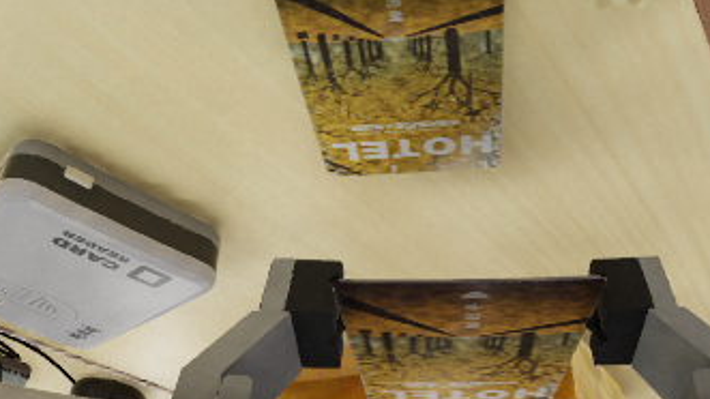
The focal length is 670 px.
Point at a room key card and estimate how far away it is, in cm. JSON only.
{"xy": [470, 324], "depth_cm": 14.0}
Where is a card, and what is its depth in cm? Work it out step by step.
Position in the image: (434, 65)
Edge pixels: (293, 65), (503, 52)
Size in the image = sqrt((503 - 293)^2 + (65 - 52)^2) = 210 px
Physical size ≈ 5.4 cm
Distance from the camera = focal length * physical size / size in the image = 670 * 5.4 / 210 = 17.2 cm
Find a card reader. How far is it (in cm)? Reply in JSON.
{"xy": [93, 262], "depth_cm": 20.8}
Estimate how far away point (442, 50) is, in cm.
16.8
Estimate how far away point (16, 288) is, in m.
0.228
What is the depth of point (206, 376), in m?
0.106
